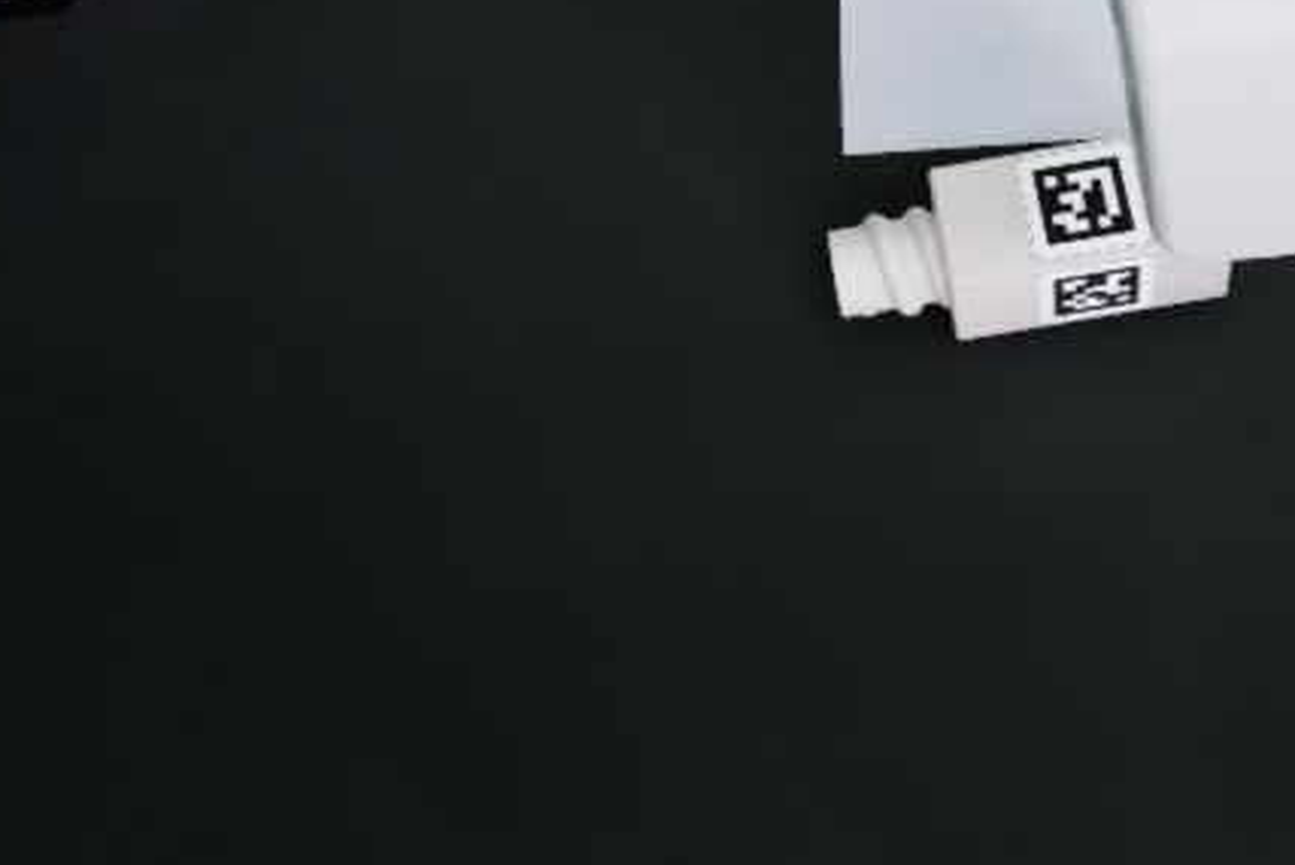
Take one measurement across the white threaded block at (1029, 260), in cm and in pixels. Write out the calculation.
Physical span ≈ 4.1 cm
Endpoints: (1012, 155), (1041, 327)
Span in pixels = √((1041 − 1012)² + (327 − 155)²) = 174 px
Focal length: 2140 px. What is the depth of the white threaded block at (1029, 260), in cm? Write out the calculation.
Depth = focal length × physical span ÷ span in pixels = 2140 × 4.1 ÷ 174 = 50.4 cm
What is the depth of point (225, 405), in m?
0.521
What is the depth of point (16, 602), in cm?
50.5
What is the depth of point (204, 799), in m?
0.475
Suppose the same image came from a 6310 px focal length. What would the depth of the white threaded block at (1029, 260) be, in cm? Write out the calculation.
Depth = focal length × physical span ÷ span in pixels = 6310 × 4.1 ÷ 174 = 148.7 cm
